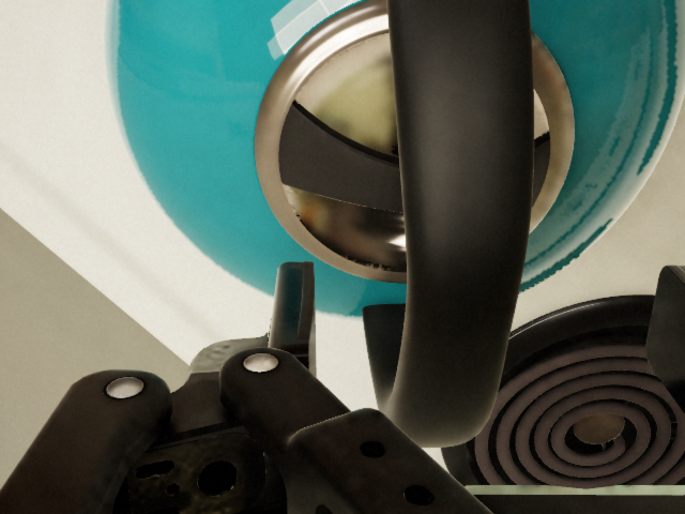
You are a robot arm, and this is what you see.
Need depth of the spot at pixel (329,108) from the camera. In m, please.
0.239m.
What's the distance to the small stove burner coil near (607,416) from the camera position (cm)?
47.3cm.
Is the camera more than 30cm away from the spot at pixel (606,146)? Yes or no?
No.
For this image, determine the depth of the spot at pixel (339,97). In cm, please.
23.7cm.
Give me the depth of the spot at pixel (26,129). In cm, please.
36.7cm.
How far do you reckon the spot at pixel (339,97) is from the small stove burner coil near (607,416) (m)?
0.313m.
